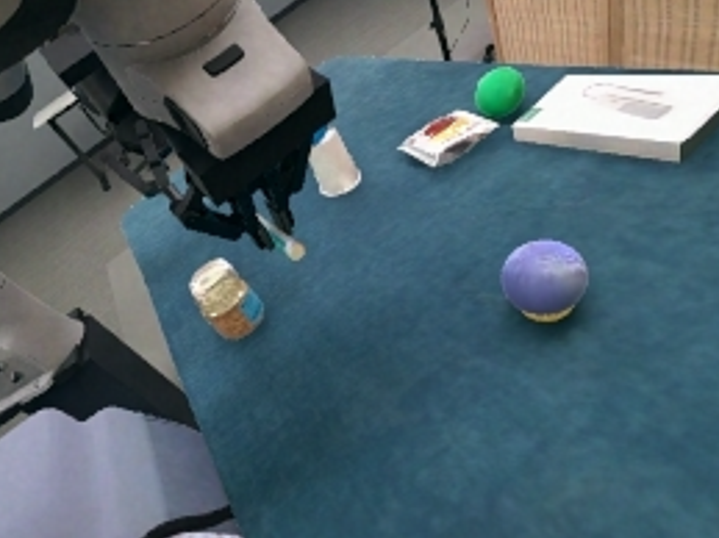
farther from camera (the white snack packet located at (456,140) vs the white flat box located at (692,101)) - the white snack packet
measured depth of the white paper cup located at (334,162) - 65.0 centimeters
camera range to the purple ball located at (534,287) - 34.6 centimeters
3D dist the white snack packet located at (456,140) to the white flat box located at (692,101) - 23.8 centimeters
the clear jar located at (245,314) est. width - 6.6 centimeters
